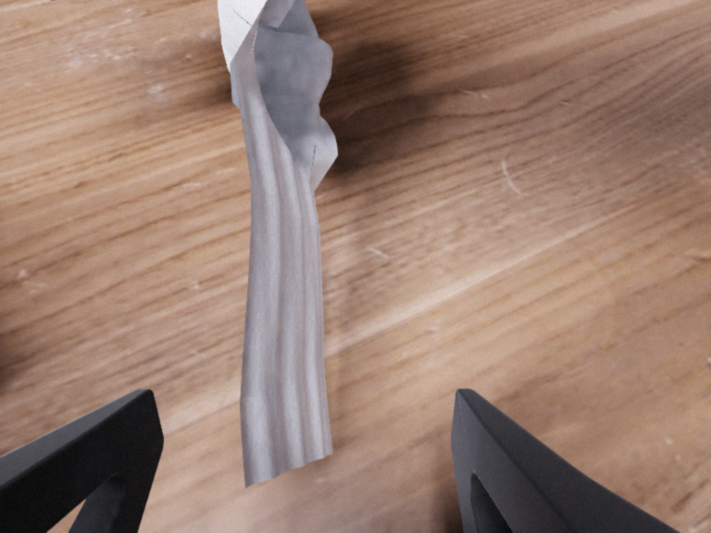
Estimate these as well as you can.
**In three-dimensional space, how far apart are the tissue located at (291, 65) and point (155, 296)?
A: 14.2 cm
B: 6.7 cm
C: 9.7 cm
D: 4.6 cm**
C

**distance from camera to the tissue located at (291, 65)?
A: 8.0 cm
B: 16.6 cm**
B

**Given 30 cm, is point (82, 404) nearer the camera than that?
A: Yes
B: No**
A

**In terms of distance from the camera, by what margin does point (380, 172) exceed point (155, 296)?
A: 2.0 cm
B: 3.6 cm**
B

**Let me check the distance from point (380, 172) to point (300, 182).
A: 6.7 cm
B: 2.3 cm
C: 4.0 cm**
A

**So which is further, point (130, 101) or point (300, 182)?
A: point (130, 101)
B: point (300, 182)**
A

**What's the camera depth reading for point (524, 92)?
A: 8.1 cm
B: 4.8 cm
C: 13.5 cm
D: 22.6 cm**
D

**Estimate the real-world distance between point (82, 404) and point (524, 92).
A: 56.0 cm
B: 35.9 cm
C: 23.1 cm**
C

